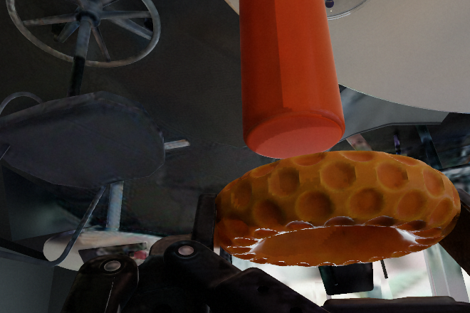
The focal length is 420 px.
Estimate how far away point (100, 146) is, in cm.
127.2
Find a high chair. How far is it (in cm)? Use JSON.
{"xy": [95, 150], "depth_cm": 129.7}
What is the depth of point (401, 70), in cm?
44.7
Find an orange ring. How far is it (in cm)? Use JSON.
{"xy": [298, 207], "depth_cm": 11.9}
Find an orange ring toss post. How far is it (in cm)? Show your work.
Position in the image: (289, 1)
Opposite edges: (240, 59), (333, 56)
Size in pixels = sqrt((333 - 240)^2 + (59 - 56)^2) = 93 px
Actual size: about 3.8 cm
Distance = focal length * actual size / size in pixels = 420 * 3.8 / 93 = 17.2 cm
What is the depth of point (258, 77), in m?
0.159
